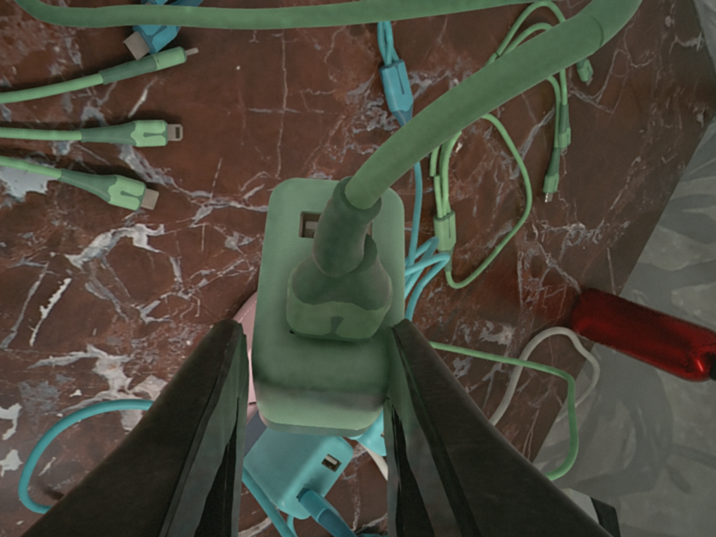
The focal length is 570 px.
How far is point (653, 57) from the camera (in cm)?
47.3
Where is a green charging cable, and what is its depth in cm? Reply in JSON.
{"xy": [439, 220], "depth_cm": 35.2}
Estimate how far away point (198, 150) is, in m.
0.25
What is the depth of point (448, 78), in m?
0.34
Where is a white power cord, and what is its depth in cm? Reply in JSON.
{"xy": [585, 393], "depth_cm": 62.2}
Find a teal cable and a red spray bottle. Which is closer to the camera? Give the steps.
Teal cable: at (25, 476), depth ≈ 20.7 cm
Red spray bottle: at (603, 326), depth ≈ 50.5 cm
Depths: 20.7 < 50.5
Answer: teal cable
